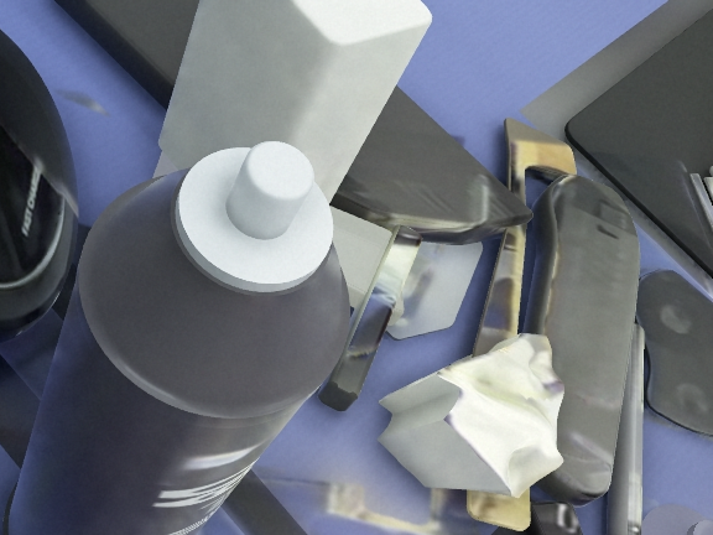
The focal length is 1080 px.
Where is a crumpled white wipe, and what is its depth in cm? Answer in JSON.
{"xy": [500, 442], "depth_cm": 35.8}
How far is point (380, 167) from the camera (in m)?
0.425
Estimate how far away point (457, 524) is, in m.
0.377
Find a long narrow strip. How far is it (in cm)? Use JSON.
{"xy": [508, 271], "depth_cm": 42.3}
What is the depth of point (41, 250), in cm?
36.3
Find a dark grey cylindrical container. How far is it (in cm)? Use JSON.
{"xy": [178, 378], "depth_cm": 19.3}
